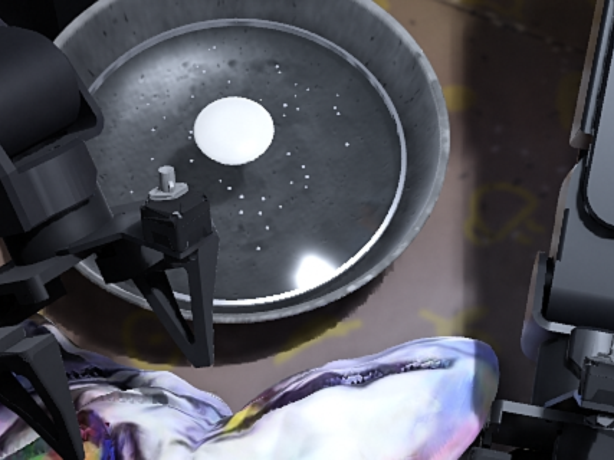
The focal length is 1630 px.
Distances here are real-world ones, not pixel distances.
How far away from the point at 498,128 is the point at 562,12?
0.12 m

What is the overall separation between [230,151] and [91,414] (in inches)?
7.87

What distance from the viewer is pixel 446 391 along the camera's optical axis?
967 mm

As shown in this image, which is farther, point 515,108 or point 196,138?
point 515,108

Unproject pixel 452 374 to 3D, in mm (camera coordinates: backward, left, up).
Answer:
(-970, -87, -86)

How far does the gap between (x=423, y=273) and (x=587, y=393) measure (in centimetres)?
28.9

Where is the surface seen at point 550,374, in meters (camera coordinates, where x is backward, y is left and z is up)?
(-0.886, -0.132, -0.079)

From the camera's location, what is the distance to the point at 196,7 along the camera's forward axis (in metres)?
1.14

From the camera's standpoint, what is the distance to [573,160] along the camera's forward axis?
1122 mm

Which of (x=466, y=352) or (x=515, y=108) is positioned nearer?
(x=466, y=352)

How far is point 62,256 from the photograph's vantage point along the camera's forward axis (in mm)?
819

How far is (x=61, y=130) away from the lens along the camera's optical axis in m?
0.85

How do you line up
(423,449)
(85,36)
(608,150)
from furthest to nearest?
(85,36) > (423,449) > (608,150)

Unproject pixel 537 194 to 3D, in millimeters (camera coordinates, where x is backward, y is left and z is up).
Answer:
(-1108, -157, 24)

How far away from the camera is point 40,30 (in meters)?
1.54

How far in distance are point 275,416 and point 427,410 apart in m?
0.10

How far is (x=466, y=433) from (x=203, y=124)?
26.2 cm

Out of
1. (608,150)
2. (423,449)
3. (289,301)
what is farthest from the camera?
(289,301)

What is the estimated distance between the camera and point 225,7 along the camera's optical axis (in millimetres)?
1141

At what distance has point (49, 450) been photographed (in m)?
0.95

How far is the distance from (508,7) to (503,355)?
282mm

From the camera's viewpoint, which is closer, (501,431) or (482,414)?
(501,431)

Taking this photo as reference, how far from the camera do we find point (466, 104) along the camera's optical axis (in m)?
1.14
